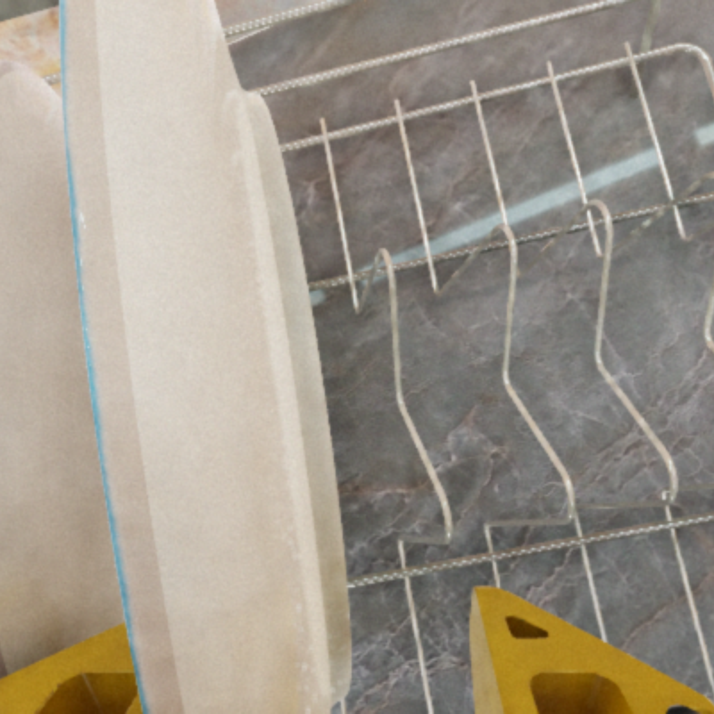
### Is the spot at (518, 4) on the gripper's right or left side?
right

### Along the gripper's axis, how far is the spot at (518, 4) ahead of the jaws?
25.6 centimetres

